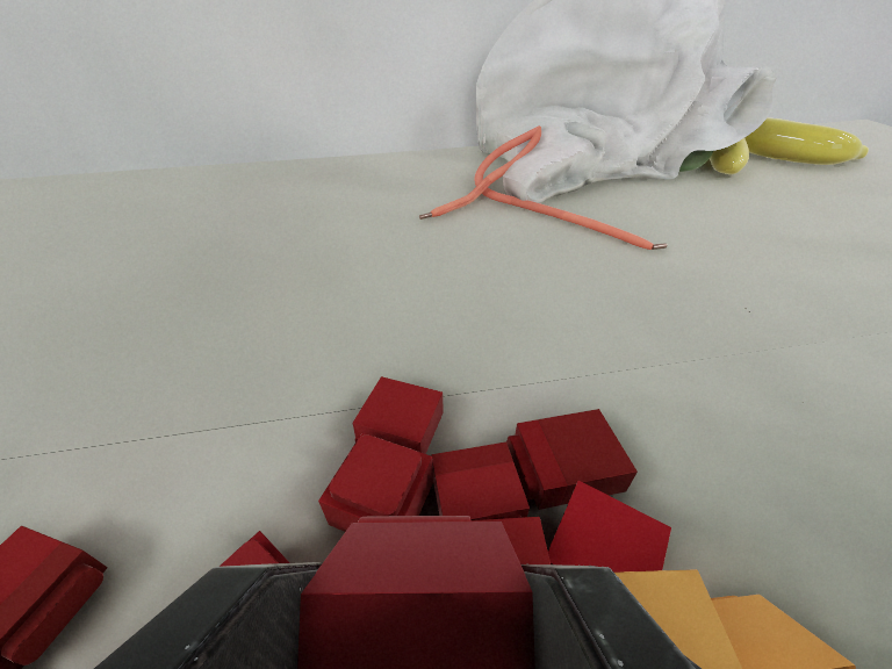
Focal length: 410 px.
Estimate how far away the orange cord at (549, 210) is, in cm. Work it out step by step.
Actual size ≈ 16.7 cm
Endpoints: (484, 190), (664, 248)
Size in the image = √((664 − 484)² + (248 − 190)²) = 189 px
Distance from the camera = focal length × actual size / size in the image = 410 × 16.7 / 189 = 36.2 cm
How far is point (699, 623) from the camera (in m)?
0.081
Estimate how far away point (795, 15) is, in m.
0.506
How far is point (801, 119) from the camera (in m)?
0.598
